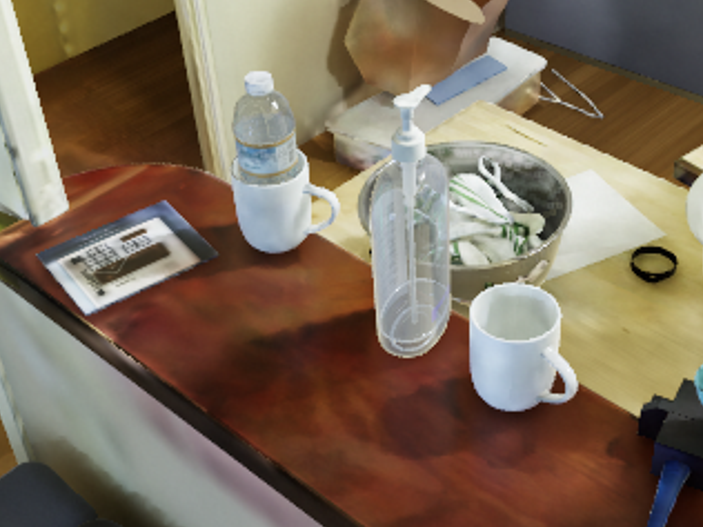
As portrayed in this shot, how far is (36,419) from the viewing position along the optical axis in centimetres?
177.7

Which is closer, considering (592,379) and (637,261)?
(592,379)

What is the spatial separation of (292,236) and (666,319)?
47.4cm

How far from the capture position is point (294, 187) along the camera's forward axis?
1.261 meters

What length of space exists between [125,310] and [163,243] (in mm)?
110

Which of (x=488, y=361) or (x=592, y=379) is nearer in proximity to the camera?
(x=488, y=361)

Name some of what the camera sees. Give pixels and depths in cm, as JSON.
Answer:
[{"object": "white mug", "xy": [523, 350], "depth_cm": 104.1}, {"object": "clear pump bottle", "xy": [423, 221], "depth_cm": 107.2}, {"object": "booklet", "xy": [112, 279], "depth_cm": 129.7}, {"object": "plastic water bottle", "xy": [256, 150], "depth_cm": 123.1}]

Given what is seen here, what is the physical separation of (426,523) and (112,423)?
64.4 cm

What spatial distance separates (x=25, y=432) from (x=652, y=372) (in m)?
0.990

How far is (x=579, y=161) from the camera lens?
5.568 feet

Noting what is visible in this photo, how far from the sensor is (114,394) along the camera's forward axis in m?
1.481

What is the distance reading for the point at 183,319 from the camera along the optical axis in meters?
1.243

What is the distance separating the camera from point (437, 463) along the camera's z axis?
1.065 m

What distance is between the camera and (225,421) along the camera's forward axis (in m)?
1.125

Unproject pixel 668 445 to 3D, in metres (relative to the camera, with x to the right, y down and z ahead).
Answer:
(0.271, 0.156, 1.005)

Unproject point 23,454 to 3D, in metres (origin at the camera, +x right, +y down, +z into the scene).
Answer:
(-0.512, 0.300, 1.889)

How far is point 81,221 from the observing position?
139.0cm
